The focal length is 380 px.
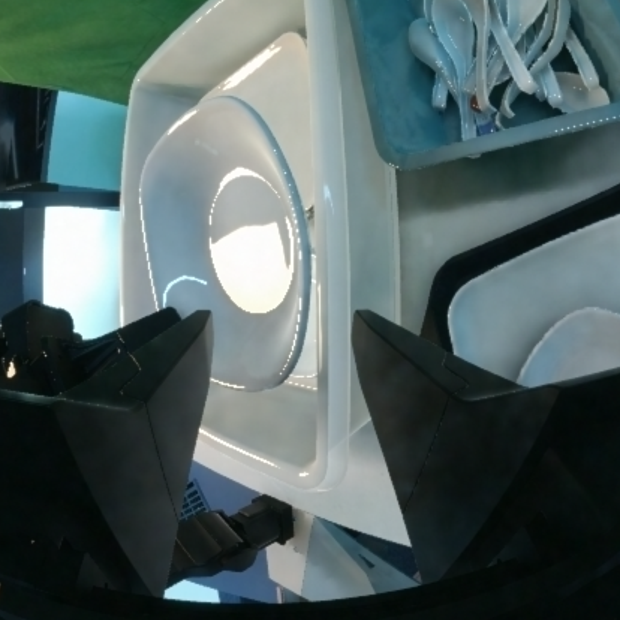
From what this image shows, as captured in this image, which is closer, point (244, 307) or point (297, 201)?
point (297, 201)

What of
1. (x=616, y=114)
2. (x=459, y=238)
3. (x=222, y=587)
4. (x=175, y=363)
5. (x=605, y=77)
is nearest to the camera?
(x=175, y=363)

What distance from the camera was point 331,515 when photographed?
47.0 centimetres

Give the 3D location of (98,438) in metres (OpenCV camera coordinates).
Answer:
(-0.025, 0.016, 0.040)

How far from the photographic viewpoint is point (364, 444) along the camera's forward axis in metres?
0.431

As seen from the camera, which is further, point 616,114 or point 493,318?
point 493,318

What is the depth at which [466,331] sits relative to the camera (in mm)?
321

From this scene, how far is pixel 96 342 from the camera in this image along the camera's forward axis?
0.187 metres

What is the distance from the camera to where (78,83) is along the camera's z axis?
1.634 ft

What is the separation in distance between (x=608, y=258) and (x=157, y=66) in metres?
0.597

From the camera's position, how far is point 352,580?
45.4 cm

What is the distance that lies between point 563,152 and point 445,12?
0.167 meters

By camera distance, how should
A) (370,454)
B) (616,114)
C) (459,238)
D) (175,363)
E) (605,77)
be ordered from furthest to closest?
(370,454)
(459,238)
(605,77)
(616,114)
(175,363)

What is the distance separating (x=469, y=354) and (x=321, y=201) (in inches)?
7.43

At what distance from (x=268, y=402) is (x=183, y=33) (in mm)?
480

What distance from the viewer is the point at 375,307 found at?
34.5 cm

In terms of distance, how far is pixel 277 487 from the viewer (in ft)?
1.764

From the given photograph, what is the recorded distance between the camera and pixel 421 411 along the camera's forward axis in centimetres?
7.1

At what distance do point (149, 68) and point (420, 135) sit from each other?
0.419 meters

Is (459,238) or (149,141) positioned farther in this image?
(149,141)

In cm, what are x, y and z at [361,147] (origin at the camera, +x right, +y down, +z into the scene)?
(4.8, -14.4, 32.0)

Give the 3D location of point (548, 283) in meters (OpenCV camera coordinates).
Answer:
(0.199, -0.016, 0.278)

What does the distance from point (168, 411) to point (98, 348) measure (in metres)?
0.150
